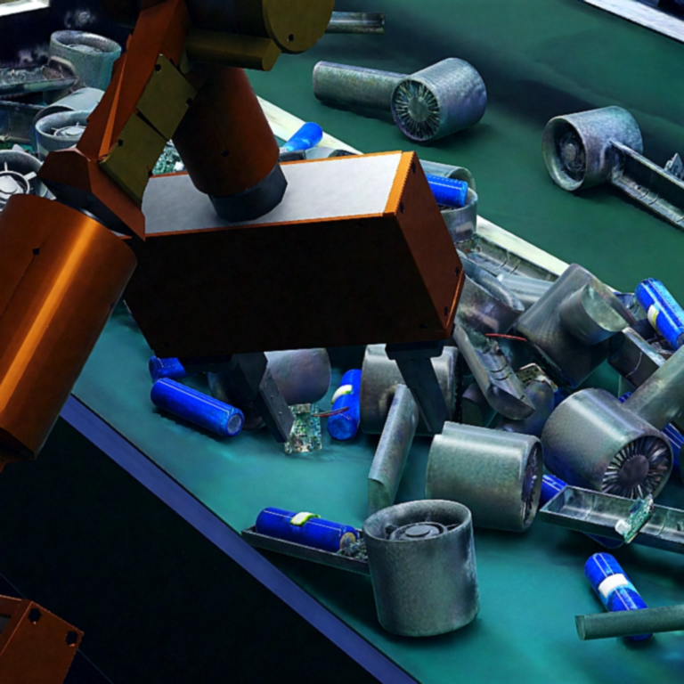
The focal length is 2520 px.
- distance from the grey fan housing @ <404, 574> to the blue battery @ <657, 299>: 0.30 metres
- distance from pixel <556, 173> to pixel <37, 260>: 0.85 metres
- distance from pixel <510, 548> to pixel <386, 126>: 0.65 metres
- distance from pixel <508, 552> to pixel <325, 240>: 0.24 metres
